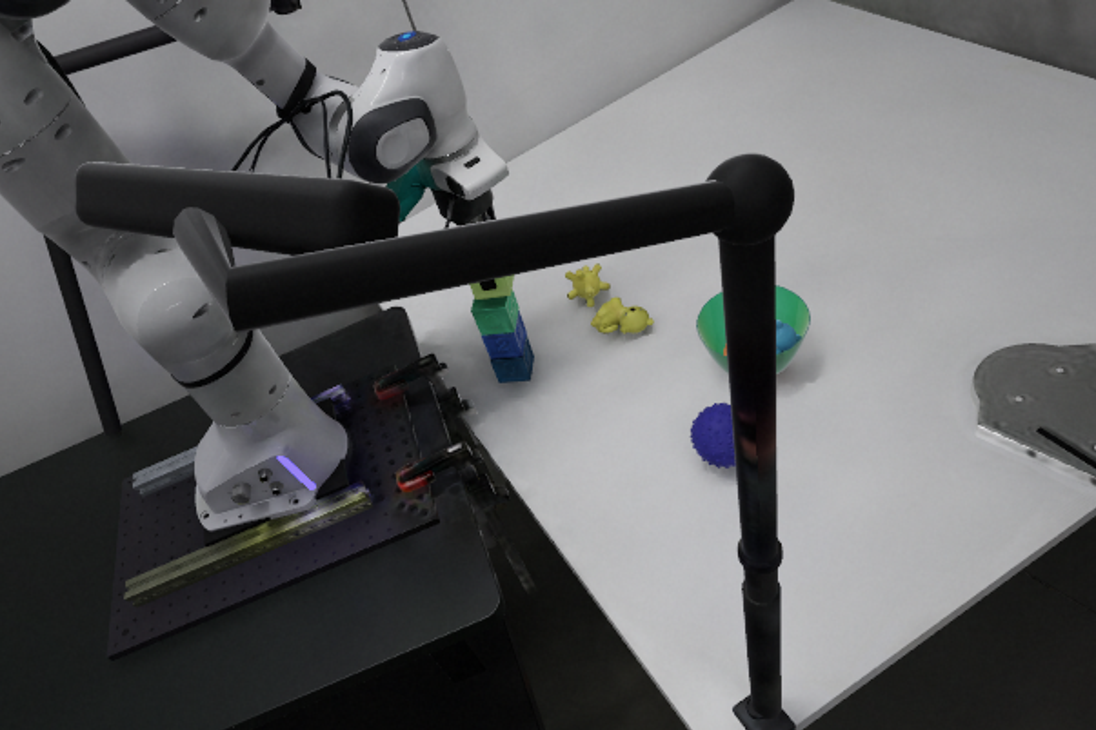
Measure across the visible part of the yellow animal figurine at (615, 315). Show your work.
Actual span: about 8.8 cm
Endpoints: (594, 315), (648, 315)
Span in the image = 648 - 594 = 54 px
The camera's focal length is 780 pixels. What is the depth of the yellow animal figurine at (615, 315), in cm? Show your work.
Depth = focal length * actual span / span in the image = 780 * 8.8 / 54 = 127.1 cm
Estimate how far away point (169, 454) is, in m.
1.22
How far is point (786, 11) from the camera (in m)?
1.76
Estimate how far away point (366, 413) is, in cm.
113.2
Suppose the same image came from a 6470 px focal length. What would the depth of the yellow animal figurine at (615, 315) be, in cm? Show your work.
Depth = focal length * actual span / span in the image = 6470 * 8.8 / 54 = 1054.4 cm
